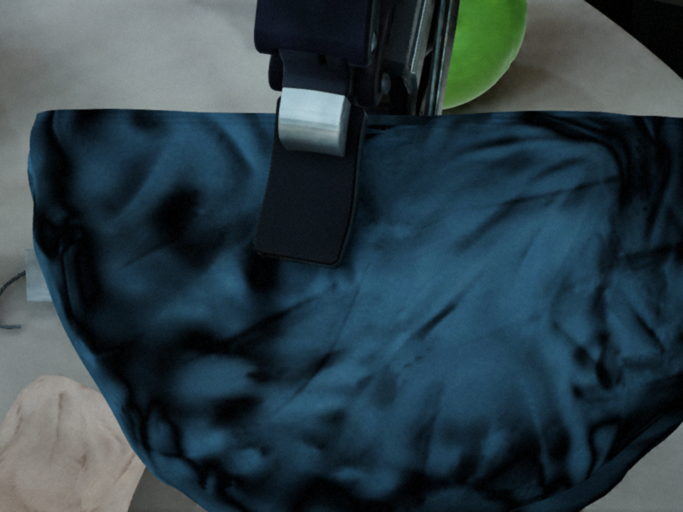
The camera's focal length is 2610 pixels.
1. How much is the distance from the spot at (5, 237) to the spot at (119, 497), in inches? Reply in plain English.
Approximately 7.8 inches.
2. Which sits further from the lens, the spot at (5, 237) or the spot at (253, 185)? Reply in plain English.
The spot at (5, 237), I'd say.
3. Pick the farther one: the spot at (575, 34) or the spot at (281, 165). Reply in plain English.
Farther: the spot at (575, 34)
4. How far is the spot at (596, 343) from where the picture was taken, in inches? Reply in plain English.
It's about 23.8 inches away.
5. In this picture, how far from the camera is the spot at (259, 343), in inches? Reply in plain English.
It's about 24.4 inches away.
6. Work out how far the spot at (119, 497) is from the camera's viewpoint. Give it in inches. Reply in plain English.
Estimated at 30.5 inches.
